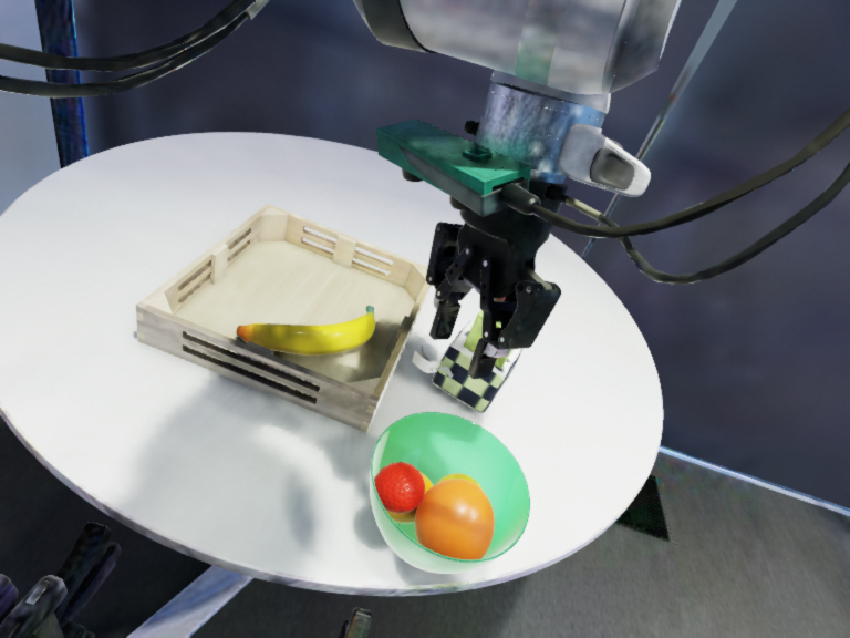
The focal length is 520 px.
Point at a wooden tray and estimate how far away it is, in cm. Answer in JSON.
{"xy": [200, 315], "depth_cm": 64.2}
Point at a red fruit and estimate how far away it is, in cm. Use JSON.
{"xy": [397, 485], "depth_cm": 43.4}
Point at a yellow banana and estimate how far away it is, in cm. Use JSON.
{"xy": [265, 336], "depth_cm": 60.9}
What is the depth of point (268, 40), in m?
1.28
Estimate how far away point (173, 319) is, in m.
0.56
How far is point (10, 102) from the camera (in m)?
1.22
